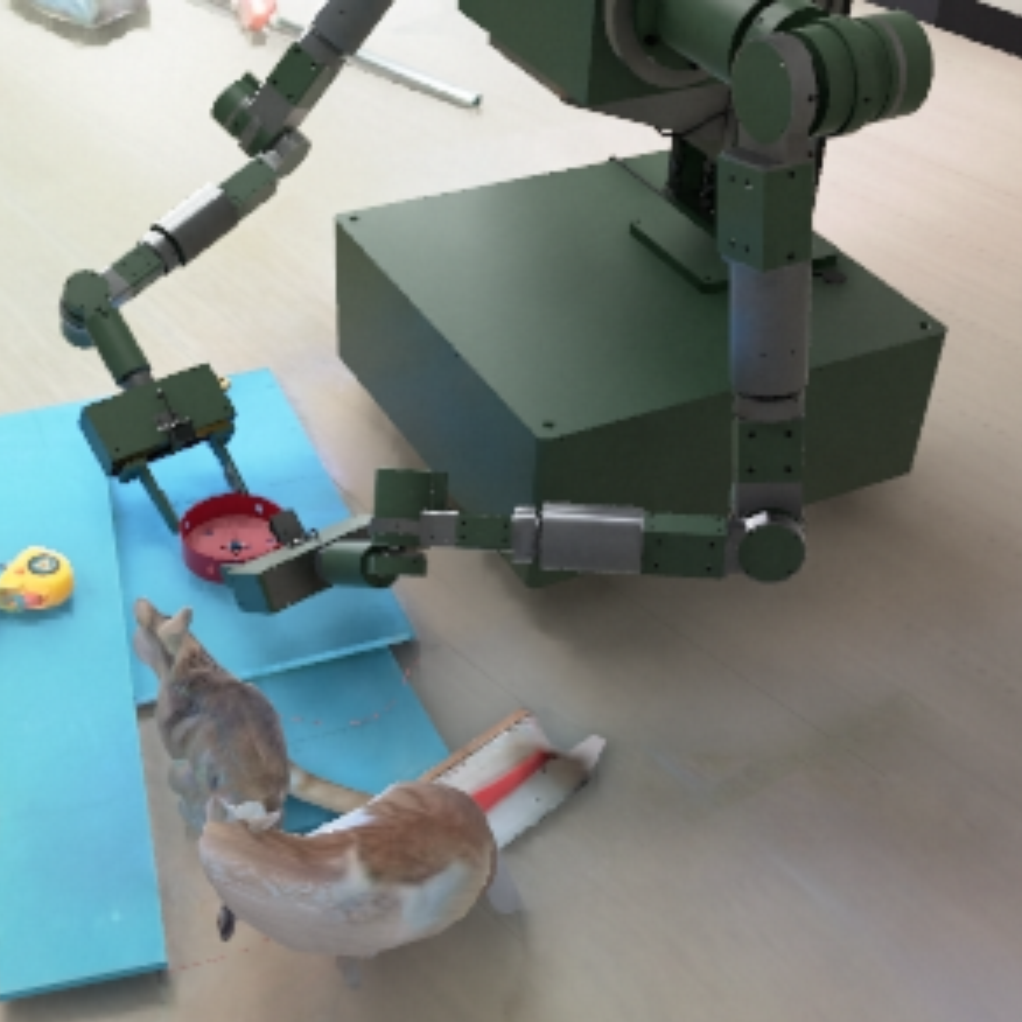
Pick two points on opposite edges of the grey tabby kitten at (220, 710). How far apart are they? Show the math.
Physical size ≈ 10.1 cm
Endpoints: (157, 727), (265, 699)
Apparent size = sqrt((265 - 157)^2 + (727 - 699)^2) = 112 px
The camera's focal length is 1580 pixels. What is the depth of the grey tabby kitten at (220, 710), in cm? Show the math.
Distance = focal length * physical size / apparent size = 1580 * 10.1 / 112 = 142.5 cm
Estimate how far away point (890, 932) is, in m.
1.375
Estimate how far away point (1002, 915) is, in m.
1.396
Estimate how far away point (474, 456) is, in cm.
166.7
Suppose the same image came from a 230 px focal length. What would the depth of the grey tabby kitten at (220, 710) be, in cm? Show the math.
Distance = focal length * physical size / apparent size = 230 * 10.1 / 112 = 20.7 cm
